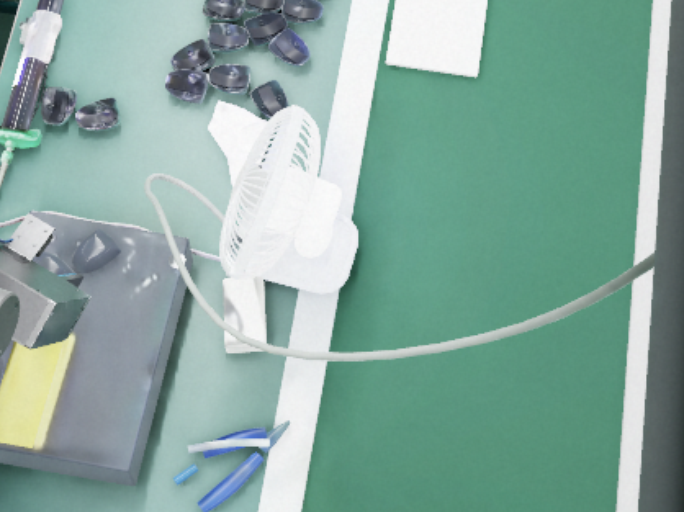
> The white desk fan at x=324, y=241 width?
0.10 m.
